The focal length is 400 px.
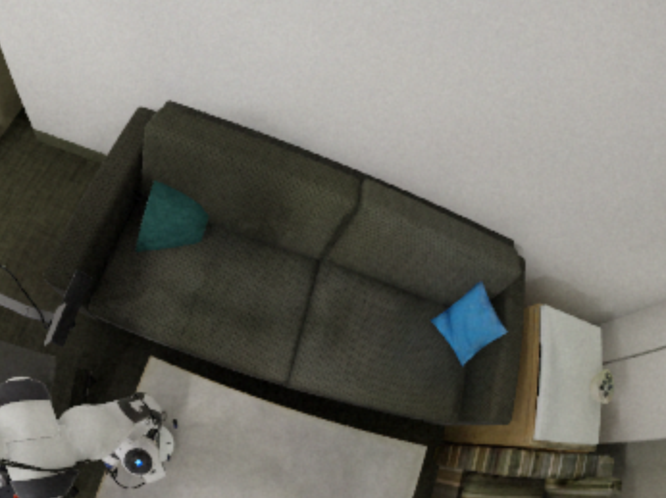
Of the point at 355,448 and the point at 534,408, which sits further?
the point at 534,408

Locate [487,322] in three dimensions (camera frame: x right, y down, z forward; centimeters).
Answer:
(63.3, 29.6, 153.4)

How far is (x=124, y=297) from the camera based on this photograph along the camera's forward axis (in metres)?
1.264

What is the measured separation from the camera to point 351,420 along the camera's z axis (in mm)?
1833

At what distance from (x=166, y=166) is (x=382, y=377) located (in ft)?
3.675

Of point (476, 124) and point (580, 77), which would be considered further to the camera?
point (476, 124)

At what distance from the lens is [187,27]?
3.324 feet

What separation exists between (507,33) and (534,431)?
4.819 ft

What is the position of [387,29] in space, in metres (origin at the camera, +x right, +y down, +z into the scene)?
(0.157, -0.564, 0.929)

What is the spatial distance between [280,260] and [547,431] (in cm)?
133.1

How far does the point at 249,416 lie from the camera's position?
1.276m

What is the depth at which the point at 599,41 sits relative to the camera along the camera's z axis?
77.3cm

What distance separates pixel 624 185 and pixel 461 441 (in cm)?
139.8

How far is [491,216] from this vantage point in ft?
5.096

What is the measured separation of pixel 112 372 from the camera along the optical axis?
1523 millimetres

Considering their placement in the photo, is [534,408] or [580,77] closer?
[580,77]

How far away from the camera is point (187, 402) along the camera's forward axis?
1219 millimetres
